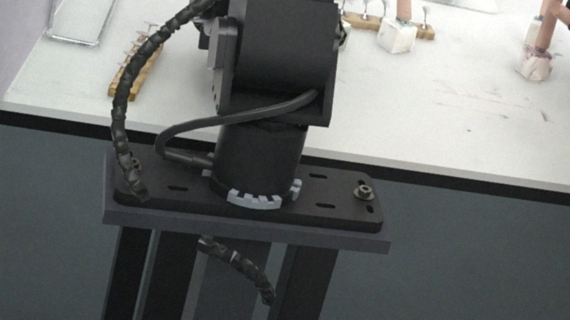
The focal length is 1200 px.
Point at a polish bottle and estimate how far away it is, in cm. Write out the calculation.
Location: (536, 60)
Opposite edges: (518, 58), (551, 69)
Apparent size = √((551 - 518)² + (69 - 58)²) = 35 px
True size ≈ 3.7 cm
Depth = focal length × true size / apparent size = 1200 × 3.7 / 35 = 126.9 cm
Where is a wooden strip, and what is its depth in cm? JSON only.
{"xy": [368, 21], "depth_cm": 126.4}
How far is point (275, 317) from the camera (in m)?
1.153
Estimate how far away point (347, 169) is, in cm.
102.9
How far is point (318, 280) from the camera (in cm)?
112.9
